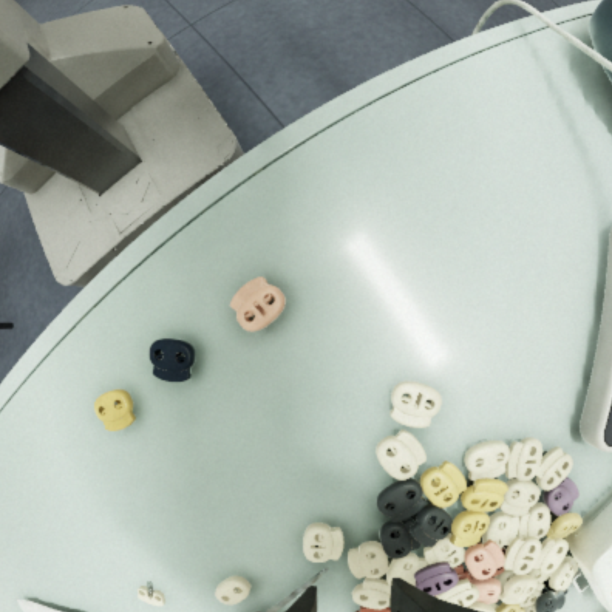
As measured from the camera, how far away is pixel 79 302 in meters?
0.147

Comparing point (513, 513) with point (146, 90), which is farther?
point (146, 90)

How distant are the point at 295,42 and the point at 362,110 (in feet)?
3.568

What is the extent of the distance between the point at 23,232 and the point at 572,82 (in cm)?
139.2

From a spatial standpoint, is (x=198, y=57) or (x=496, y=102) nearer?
(x=496, y=102)

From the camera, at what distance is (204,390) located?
142 millimetres

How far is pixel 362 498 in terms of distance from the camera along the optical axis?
0.448 feet

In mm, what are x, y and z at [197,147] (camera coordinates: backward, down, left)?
(-688, -322, 222)

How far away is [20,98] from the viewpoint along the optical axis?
358 millimetres

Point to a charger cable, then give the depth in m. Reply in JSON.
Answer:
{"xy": [537, 14], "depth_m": 0.120}

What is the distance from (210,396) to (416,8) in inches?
53.35

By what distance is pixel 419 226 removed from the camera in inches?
5.43

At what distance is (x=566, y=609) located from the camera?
4.93 inches

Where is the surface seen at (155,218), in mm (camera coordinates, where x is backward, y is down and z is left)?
(-712, -183, 310)

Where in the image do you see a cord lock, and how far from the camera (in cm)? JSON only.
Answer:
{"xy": [254, 303], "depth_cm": 14.0}

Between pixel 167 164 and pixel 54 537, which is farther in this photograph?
pixel 167 164

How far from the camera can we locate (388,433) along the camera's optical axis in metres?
0.137

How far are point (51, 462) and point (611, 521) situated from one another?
0.277m

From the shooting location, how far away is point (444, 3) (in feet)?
3.018
